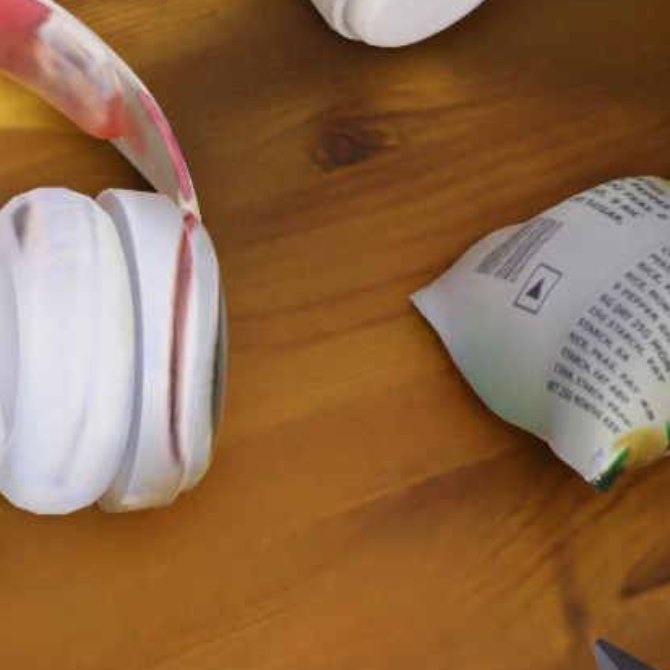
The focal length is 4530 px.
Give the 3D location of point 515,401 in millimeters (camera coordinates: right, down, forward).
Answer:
(48, 18, 1210)

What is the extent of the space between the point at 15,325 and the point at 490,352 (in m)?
0.127

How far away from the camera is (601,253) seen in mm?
1197

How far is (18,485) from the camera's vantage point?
1176 millimetres

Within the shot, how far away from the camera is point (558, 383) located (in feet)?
3.895

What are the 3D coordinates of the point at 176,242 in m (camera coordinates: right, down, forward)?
(-0.041, -0.024, 1.171)

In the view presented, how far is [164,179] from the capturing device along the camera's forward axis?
1.228 m

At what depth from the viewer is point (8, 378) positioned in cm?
121.1

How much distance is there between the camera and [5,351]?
1.212 m

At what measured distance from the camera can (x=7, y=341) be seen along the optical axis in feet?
3.977

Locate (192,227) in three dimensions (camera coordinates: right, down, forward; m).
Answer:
(-0.037, -0.028, 1.184)

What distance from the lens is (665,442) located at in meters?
1.180

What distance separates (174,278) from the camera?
1.164 m
